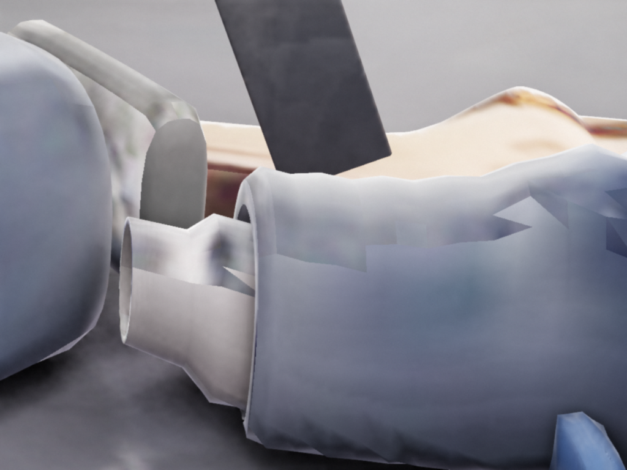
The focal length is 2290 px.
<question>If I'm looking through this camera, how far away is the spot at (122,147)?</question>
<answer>It's about 46.2 centimetres away.</answer>
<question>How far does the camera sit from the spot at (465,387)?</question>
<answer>Estimated at 42.1 centimetres.</answer>
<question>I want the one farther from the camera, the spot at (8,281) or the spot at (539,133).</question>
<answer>The more distant is the spot at (539,133).</answer>
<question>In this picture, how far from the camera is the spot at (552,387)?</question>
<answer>It's about 42.2 centimetres away.</answer>
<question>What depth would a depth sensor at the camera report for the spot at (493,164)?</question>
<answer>The camera is 55.0 centimetres from the spot at (493,164).</answer>
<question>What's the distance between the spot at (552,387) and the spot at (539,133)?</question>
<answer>My estimate is 15.5 centimetres.</answer>
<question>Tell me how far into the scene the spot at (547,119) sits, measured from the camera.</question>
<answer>Close to 57.7 centimetres.</answer>
